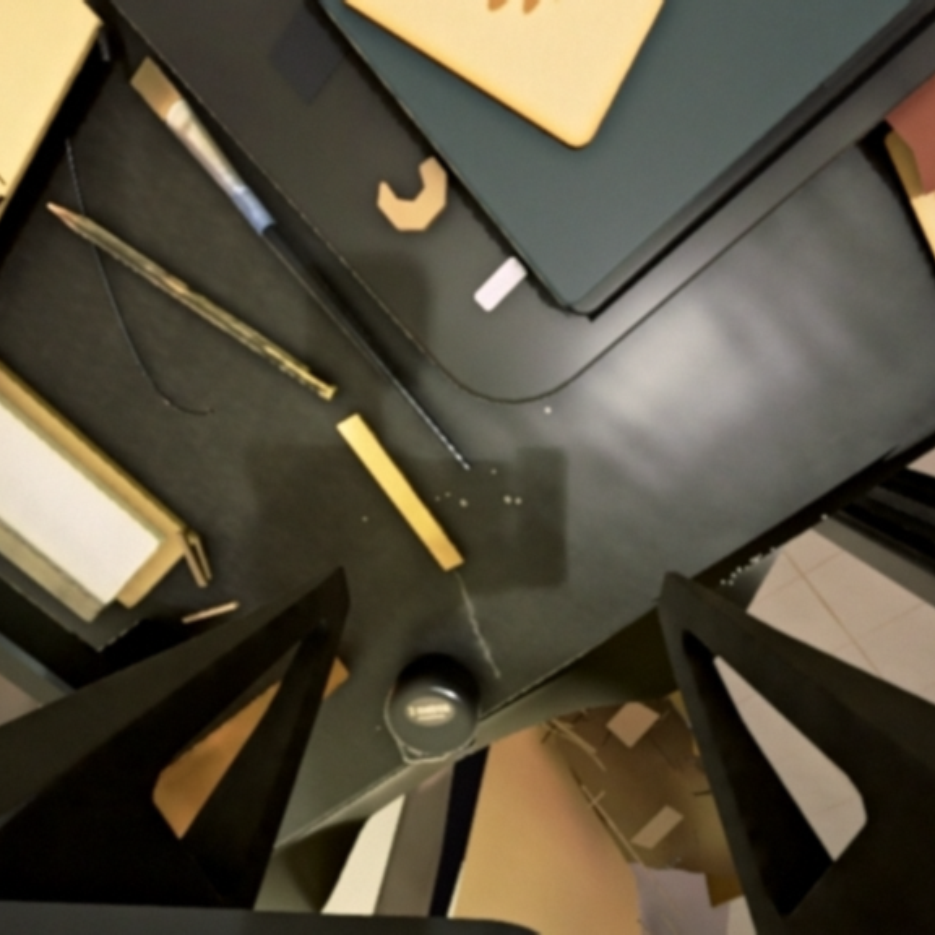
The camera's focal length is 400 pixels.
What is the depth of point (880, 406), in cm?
16.7
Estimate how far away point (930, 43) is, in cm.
11.9
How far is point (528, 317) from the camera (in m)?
0.15
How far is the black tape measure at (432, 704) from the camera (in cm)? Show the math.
Physical size ~ 5.6 cm
Edges: (429, 657), (437, 759)
Size in pixels = sqrt((437 - 429)**2 + (759 - 657)**2) = 102 px
Distance from the camera = focal length * physical size / size in pixels = 400 * 5.6 / 102 = 22.0 cm
